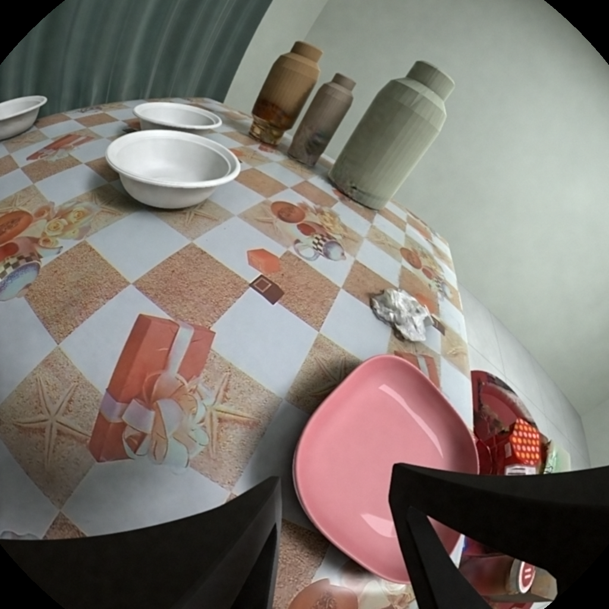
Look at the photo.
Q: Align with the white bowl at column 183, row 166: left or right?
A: left
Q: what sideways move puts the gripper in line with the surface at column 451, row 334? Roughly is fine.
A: right: 7 inches
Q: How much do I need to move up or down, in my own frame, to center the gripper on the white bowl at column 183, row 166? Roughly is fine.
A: up: 9 inches
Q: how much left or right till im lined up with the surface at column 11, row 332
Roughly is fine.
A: left: 7 inches
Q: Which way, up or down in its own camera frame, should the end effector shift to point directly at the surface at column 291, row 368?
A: up
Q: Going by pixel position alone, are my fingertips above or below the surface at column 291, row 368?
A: below
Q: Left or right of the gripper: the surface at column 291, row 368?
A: left
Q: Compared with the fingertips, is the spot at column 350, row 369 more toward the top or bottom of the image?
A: top
